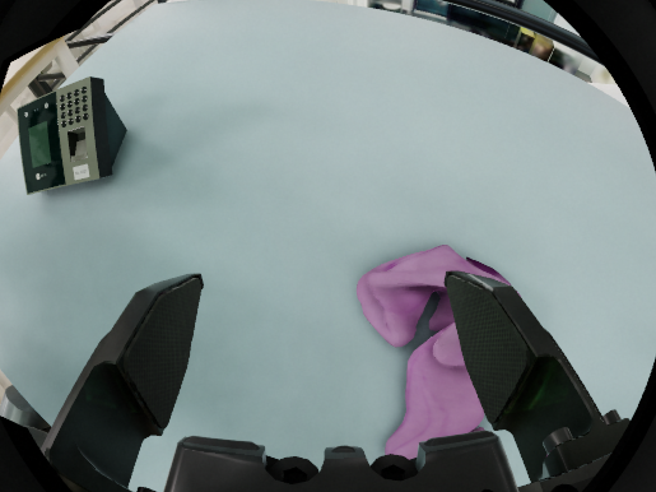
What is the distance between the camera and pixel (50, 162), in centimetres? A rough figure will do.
32 cm
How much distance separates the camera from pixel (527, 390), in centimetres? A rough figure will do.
6 cm
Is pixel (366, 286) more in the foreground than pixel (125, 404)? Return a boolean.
false
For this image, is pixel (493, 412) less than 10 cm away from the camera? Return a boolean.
true
